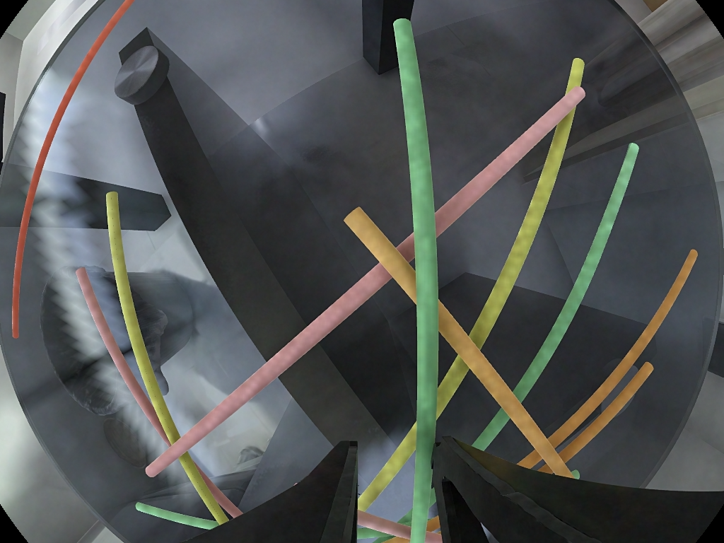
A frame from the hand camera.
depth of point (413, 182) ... 7.5cm
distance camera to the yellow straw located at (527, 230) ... 9.0cm
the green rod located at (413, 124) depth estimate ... 7.3cm
